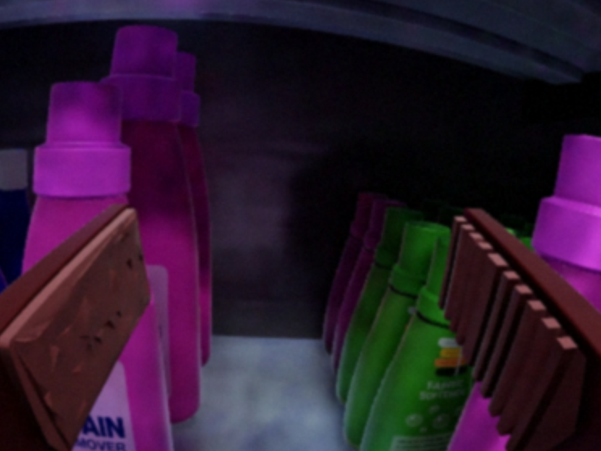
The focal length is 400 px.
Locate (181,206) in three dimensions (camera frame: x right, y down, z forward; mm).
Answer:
(-73, -12, 238)

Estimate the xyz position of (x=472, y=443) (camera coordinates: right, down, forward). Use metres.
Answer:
(0.072, 0.090, 0.138)

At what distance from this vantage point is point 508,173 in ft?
1.385

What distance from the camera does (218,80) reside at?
0.360 metres

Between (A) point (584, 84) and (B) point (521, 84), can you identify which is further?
(B) point (521, 84)

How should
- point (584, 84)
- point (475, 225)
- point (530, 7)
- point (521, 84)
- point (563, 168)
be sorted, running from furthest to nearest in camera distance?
point (521, 84), point (584, 84), point (530, 7), point (563, 168), point (475, 225)

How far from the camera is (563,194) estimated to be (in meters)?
0.131

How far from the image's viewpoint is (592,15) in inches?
6.41

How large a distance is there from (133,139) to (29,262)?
0.095m

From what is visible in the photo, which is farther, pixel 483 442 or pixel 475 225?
pixel 483 442

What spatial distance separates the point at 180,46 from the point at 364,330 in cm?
30.5

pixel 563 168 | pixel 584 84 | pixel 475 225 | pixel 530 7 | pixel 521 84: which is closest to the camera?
pixel 475 225

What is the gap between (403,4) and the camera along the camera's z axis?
259mm

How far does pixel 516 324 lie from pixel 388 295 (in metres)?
0.200

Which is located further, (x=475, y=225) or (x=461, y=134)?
(x=461, y=134)

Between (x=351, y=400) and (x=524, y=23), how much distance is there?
0.301 m

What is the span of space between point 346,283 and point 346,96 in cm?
18.3

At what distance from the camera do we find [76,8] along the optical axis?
0.827ft

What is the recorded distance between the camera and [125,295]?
6.7cm

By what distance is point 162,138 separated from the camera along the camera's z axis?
225 mm

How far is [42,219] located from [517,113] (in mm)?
465

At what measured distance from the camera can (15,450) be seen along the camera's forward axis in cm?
3.4

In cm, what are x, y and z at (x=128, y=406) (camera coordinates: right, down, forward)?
(-8.4, 8.7, 16.8)
